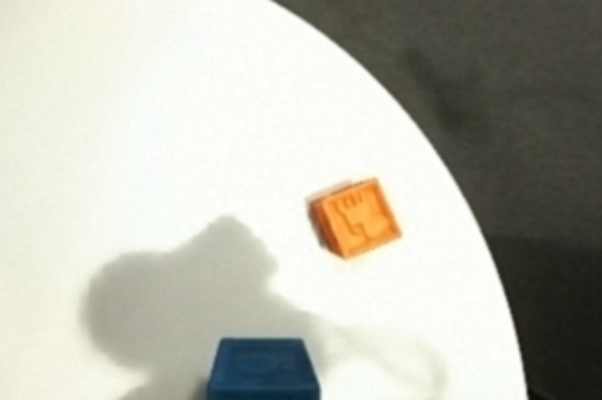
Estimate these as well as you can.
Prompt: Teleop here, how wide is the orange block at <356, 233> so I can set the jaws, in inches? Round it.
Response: Something like 3 in.

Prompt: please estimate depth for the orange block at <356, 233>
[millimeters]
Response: It's about 251 mm away.

